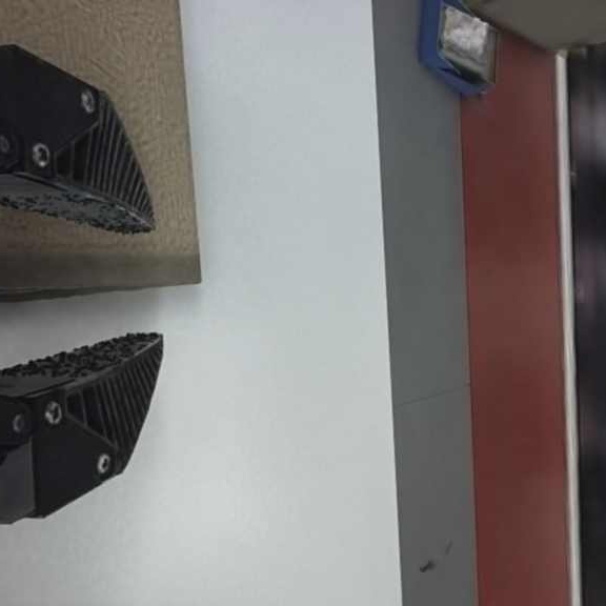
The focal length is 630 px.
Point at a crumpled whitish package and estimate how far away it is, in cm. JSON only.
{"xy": [471, 41], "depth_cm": 183.4}
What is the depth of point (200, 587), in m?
0.25
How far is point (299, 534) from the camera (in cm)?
29.7
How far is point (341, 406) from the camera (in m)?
0.32
